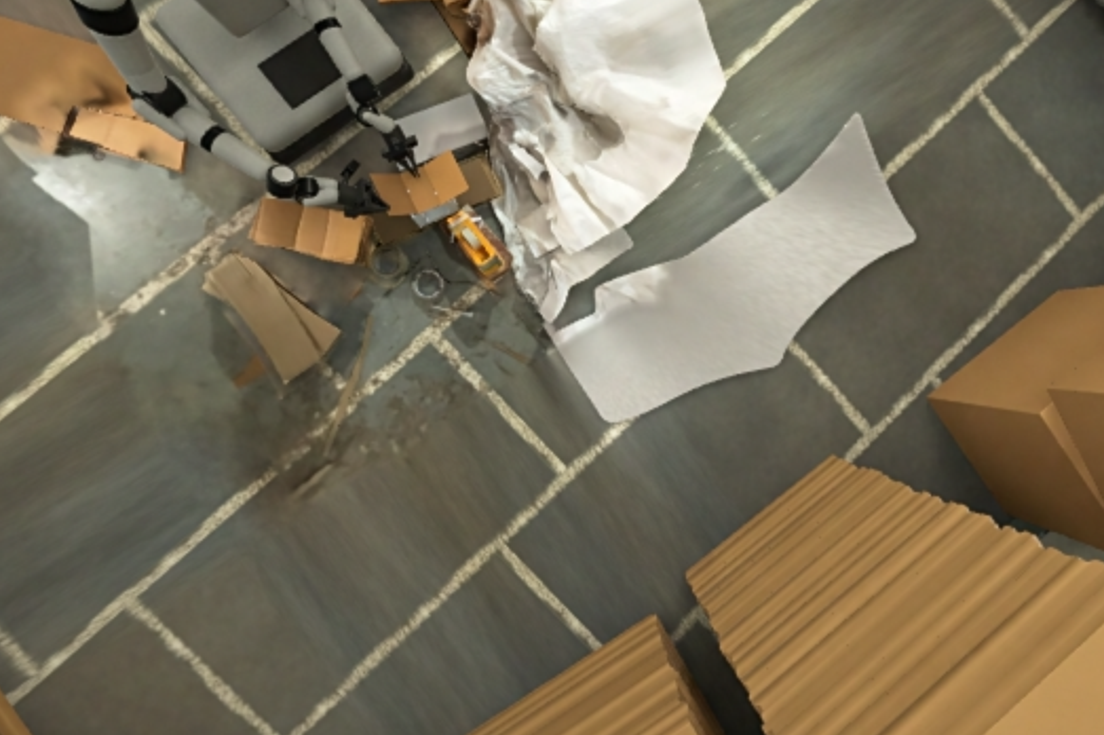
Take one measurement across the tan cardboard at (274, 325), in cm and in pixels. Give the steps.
True span ≈ 39.2 cm
Endpoints: (227, 259), (306, 369)
Span in the image = √((306 − 227)² + (369 − 259)²) = 135 px
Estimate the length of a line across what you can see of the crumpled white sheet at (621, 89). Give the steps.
True span ≈ 73.8 cm
Endpoints: (487, 135), (717, 58)
Span in the image = √((717 − 487)² + (135 − 58)²) = 243 px
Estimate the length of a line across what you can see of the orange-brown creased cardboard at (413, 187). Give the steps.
True span ≈ 23.1 cm
Endpoints: (380, 197), (462, 173)
Span in the image = √((462 − 380)² + (197 − 173)²) = 85 px
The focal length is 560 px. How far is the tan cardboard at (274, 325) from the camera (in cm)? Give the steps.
Distance = focal length × true span ÷ span in the image = 560 × 39.2 ÷ 135 = 162.6 cm
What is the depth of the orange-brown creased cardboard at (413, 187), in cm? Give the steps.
Distance = focal length × true span ÷ span in the image = 560 × 23.1 ÷ 85 = 152.2 cm
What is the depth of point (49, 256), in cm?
163.8
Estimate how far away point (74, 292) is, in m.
1.64
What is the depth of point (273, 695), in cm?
168.1
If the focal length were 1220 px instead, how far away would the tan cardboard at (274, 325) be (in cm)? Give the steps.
Distance = focal length × true span ÷ span in the image = 1220 × 39.2 ÷ 135 = 354.3 cm
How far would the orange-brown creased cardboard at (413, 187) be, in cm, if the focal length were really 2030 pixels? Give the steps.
Distance = focal length × true span ÷ span in the image = 2030 × 23.1 ÷ 85 = 551.7 cm
